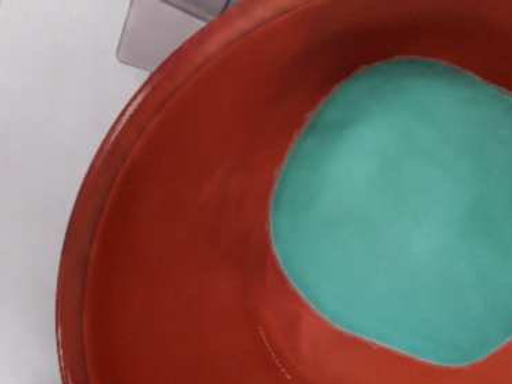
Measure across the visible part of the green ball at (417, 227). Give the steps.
Real span ≈ 5.9 cm
Endpoints: (361, 340), (491, 82)
Span in the image = √((491 − 361)² + (340 − 82)²) = 289 px
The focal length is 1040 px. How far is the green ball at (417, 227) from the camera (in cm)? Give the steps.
Depth = focal length × real span ÷ span in the image = 1040 × 5.9 ÷ 289 = 21.2 cm
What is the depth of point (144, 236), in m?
0.231
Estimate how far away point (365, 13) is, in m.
0.210
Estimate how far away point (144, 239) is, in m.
0.231
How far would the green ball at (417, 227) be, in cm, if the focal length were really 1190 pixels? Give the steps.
Depth = focal length × real span ÷ span in the image = 1190 × 5.9 ÷ 289 = 24.3 cm
